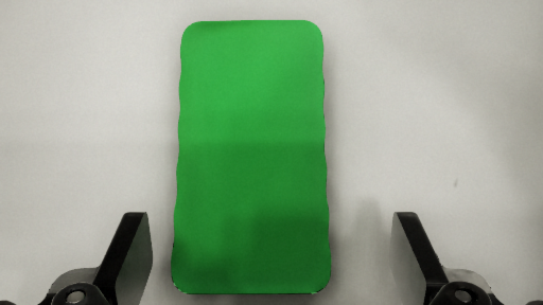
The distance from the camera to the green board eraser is 0.185 m.
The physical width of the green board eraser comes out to 0.054 m.
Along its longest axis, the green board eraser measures 0.103 m.
